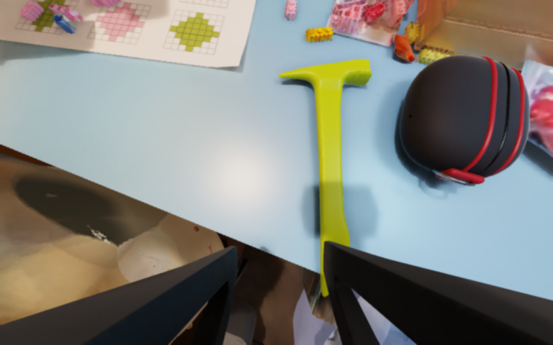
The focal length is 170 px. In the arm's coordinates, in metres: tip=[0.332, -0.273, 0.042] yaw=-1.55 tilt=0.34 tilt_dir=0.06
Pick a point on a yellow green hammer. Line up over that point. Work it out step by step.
Yellow green hammer: at (332, 201)
Where the gripper would land: (279, 241)
Gap right in the image ≈ 0.035 m
Gap up in the image ≈ 0.026 m
Image right, in the arm's axes = (cos(yaw), sin(yaw)) = (cos(-1.55), sin(-1.55)) = (0.021, -1.000)
Image up, in the arm's axes = (-sin(yaw), cos(yaw)) = (1.000, 0.021)
Move = gap right · image right + gap up · image up = 0.035 · (0.021, -1.000) + 0.026 · (1.000, 0.021) = (0.027, -0.034) m
Target = tip + move = (0.332, -0.273) + (0.027, -0.034) = (0.359, -0.307) m
Length of the move = √(0.027² + (-0.034)²) = 0.043 m
Already lined up (within 0.02 m)? 0.043 ≥ 0.02, so no
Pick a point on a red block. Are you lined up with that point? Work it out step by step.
Red block: at (369, 14)
Where the gripper would land: (279, 241)
Gap right in the image ≈ 0.075 m
Gap up in the image ≈ 0.182 m
Image right, in the arm's axes = (cos(yaw), sin(yaw)) = (cos(-1.55), sin(-1.55)) = (0.021, -1.000)
Image up, in the arm's axes = (-sin(yaw), cos(yaw)) = (1.000, 0.021)
Move = gap right · image right + gap up · image up = 0.075 · (0.021, -1.000) + 0.182 · (1.000, 0.021) = (0.184, -0.071) m
Target = tip + move = (0.332, -0.273) + (0.184, -0.071) = (0.516, -0.344) m
Length of the move = √(0.184² + (-0.071)²) = 0.197 m
Lined up (within 0.02 m)? 0.197 ≥ 0.02, so no
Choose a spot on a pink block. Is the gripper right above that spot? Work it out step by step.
Pink block: at (395, 11)
Where the gripper would land: (279, 241)
Gap right in the image ≈ 0.094 m
Gap up in the image ≈ 0.179 m
Image right, in the arm's axes = (cos(yaw), sin(yaw)) = (cos(-1.55), sin(-1.55)) = (0.021, -1.000)
Image up, in the arm's axes = (-sin(yaw), cos(yaw)) = (1.000, 0.021)
Move = gap right · image right + gap up · image up = 0.094 · (0.021, -1.000) + 0.179 · (1.000, 0.021) = (0.181, -0.090) m
Target = tip + move = (0.332, -0.273) + (0.181, -0.090) = (0.513, -0.363) m
Length of the move = √(0.181² + (-0.090)²) = 0.202 m
Lined up (within 0.02 m)? 0.202 ≥ 0.02, so no
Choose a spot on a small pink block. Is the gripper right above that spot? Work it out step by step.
Small pink block: at (33, 6)
Where the gripper would land: (279, 241)
Gap right in the image ≈ -0.219 m
Gap up in the image ≈ 0.198 m
Image right, in the arm's axes = (cos(yaw), sin(yaw)) = (cos(-1.55), sin(-1.55)) = (0.021, -1.000)
Image up, in the arm's axes = (-sin(yaw), cos(yaw)) = (1.000, 0.021)
Move = gap right · image right + gap up · image up = -0.219 · (0.021, -1.000) + 0.198 · (1.000, 0.021) = (0.193, 0.223) m
Target = tip + move = (0.332, -0.273) + (0.193, 0.223) = (0.525, -0.050) m
Length of the move = √(0.193² + 0.223²) = 0.295 m
Lined up (within 0.02 m)? 0.295 ≥ 0.02, so no
